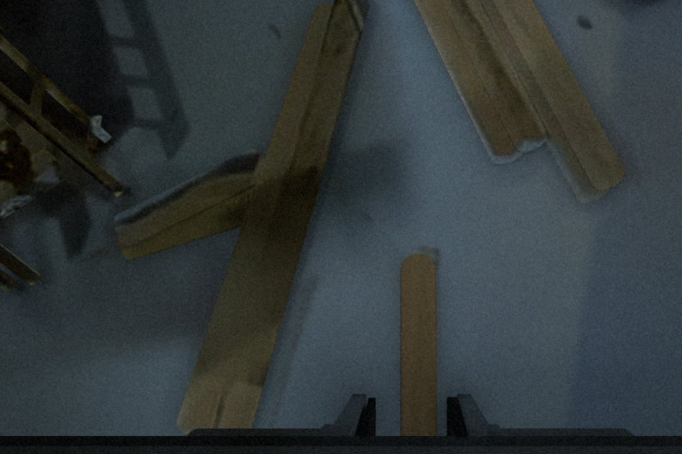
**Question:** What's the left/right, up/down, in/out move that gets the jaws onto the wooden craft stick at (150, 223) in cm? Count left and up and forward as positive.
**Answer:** 7.9, 5.7, 0.5

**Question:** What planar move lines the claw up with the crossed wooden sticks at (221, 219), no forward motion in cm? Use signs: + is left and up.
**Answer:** 5.8, 5.8

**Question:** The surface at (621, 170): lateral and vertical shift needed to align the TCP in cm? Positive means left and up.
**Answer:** -6.4, 7.3

